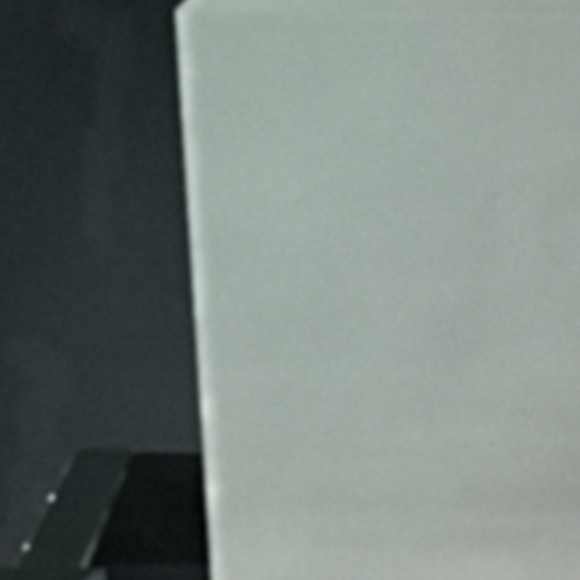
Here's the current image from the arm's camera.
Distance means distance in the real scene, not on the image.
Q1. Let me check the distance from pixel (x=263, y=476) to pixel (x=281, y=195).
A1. About 1.8 centimetres.

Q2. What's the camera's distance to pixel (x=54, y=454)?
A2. Maybe 16.7 centimetres.

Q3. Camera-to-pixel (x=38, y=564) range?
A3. I'd estimate 6.5 centimetres.

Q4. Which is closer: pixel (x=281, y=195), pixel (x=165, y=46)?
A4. pixel (x=281, y=195)

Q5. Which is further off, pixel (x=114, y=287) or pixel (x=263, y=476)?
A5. Pixel (x=114, y=287) is farther.

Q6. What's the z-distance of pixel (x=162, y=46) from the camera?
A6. 13.6 centimetres or so.

